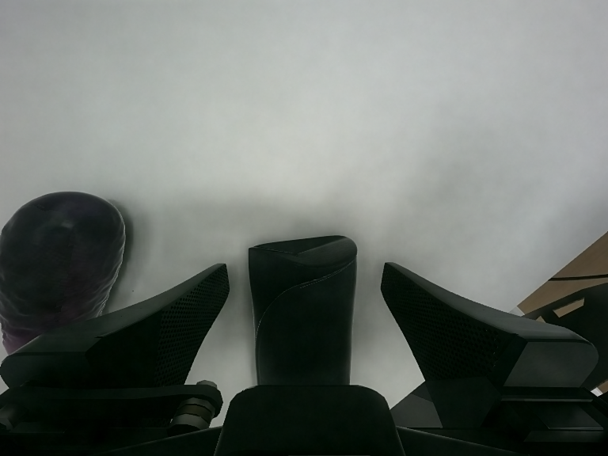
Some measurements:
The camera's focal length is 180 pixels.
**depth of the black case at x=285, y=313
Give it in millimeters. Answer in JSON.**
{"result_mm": 104}

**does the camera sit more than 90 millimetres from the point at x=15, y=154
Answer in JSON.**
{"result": true}

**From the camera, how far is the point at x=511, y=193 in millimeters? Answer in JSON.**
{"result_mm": 126}

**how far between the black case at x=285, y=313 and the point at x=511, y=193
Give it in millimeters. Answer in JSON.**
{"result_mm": 173}

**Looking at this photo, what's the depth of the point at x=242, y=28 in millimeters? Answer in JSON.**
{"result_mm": 108}

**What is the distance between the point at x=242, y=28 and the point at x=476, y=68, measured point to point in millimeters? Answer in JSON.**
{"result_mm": 144}

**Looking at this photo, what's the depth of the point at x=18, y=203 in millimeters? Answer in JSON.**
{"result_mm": 127}

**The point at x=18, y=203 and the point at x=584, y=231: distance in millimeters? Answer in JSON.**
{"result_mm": 403}

